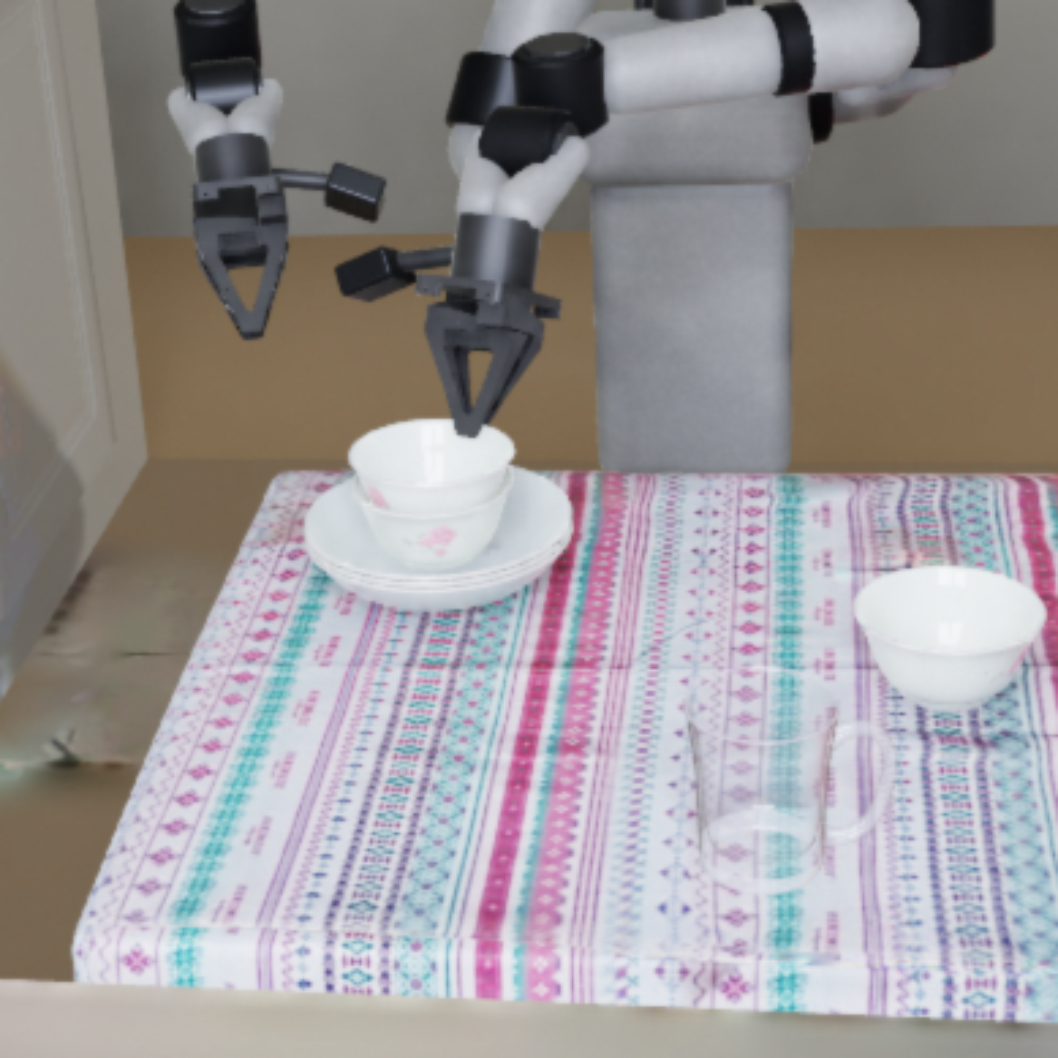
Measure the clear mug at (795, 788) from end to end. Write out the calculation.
Real span ≈ 11.2 cm
Endpoints: (782, 666), (806, 883)
Span in the image = √((806 − 782)² + (883 − 666)²) = 218 px
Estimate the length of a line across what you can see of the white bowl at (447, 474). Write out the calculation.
Real span ≈ 10.0 cm
Endpoints: (350, 466), (505, 466)
Span in the image = 505 − 350 = 155 px
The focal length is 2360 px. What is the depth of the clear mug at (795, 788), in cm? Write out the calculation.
Depth = focal length × real span ÷ span in the image = 2360 × 11.2 ÷ 218 = 121.2 cm
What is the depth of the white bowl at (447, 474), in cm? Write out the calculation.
Depth = focal length × real span ÷ span in the image = 2360 × 10.0 ÷ 155 = 152.3 cm
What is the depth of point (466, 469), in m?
1.58
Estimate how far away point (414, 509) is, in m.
1.51
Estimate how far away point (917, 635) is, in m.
1.42
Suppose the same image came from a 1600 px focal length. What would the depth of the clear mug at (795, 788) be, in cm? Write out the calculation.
Depth = focal length × real span ÷ span in the image = 1600 × 11.2 ÷ 218 = 82.2 cm
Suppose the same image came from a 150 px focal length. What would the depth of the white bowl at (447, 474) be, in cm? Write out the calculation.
Depth = focal length × real span ÷ span in the image = 150 × 10.0 ÷ 155 = 9.7 cm
